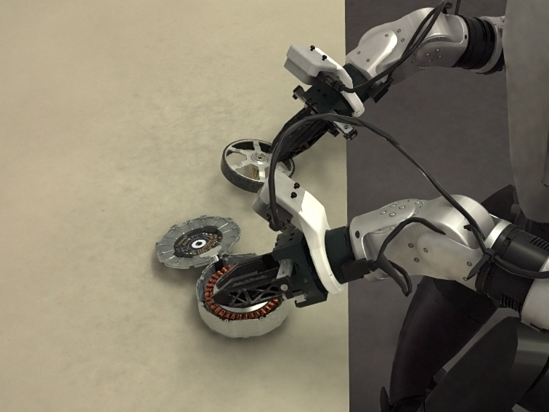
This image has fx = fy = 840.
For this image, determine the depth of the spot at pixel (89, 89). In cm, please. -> 118.0 centimeters
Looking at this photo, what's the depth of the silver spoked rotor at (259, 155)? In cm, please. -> 97.8 centimeters
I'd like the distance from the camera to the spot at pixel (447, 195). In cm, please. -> 68.3 centimeters
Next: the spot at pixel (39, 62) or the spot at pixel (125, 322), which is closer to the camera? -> The spot at pixel (125, 322)
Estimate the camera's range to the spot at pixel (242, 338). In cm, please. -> 83.9 centimeters
